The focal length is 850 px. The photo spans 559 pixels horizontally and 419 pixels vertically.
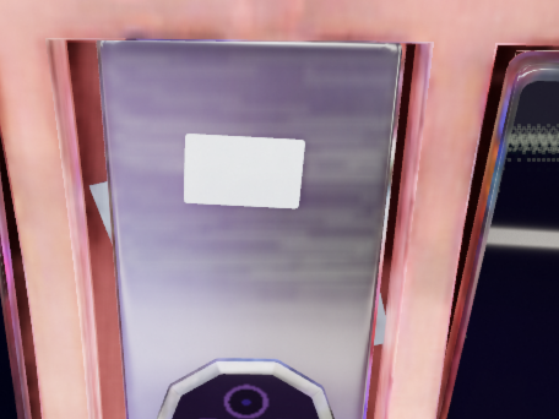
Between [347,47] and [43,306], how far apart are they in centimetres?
11.1

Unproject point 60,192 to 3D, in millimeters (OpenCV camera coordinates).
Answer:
(-57, -4, 220)

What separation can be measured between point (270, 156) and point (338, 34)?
0.130 ft

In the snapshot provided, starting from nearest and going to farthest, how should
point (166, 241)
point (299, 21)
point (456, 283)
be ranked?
point (299, 21) < point (166, 241) < point (456, 283)

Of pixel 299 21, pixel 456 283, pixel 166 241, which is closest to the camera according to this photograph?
pixel 299 21

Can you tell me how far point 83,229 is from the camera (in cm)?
24.1

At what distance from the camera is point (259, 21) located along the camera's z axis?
19.9 centimetres

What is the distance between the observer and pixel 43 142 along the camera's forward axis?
213 millimetres

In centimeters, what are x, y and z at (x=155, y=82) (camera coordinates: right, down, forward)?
(-3.1, -3.2, 21.4)

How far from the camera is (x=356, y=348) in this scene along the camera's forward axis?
25.8 centimetres

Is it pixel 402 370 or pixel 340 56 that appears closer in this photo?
pixel 340 56

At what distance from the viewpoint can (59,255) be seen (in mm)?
230

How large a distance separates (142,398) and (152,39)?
0.120 metres

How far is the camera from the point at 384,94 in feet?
0.714

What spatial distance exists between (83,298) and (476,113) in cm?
12.0

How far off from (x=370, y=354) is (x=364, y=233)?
0.044 m

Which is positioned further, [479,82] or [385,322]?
[385,322]

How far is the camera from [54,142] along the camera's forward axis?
213 mm

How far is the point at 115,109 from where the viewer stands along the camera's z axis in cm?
21.8

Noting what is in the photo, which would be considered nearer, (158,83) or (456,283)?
(158,83)

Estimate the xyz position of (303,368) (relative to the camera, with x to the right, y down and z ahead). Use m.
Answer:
(0.007, 0.049, 0.262)

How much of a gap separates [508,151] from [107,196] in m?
0.109

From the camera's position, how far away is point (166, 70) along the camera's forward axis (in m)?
0.213
